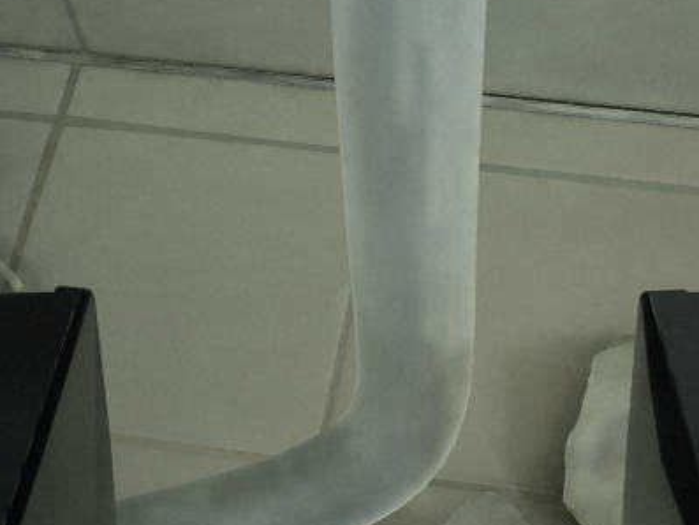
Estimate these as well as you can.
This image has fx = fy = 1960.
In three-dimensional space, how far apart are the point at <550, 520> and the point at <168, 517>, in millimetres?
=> About 442 mm, straight-line.
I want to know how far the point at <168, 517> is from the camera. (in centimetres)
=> Looks like 13.6 cm.
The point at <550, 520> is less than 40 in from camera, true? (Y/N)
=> Y
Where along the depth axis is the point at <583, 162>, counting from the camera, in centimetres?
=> Around 62.8 cm.
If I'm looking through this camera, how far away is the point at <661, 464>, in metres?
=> I'd say 0.097 m.
